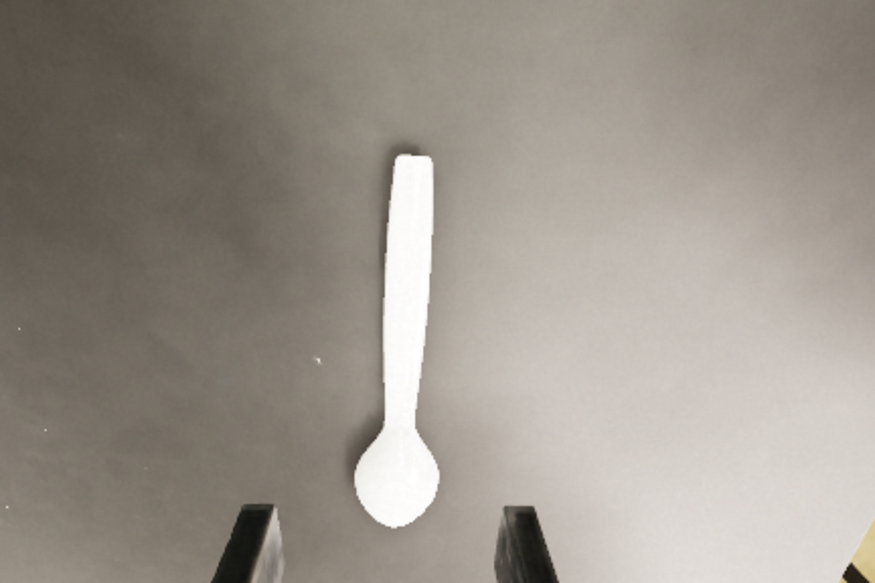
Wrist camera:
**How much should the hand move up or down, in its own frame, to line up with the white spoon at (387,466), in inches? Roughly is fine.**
1 down

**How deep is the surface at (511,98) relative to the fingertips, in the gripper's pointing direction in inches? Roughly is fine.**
2

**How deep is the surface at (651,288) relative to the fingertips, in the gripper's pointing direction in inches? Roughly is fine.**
2

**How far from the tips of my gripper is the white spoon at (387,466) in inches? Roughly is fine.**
2

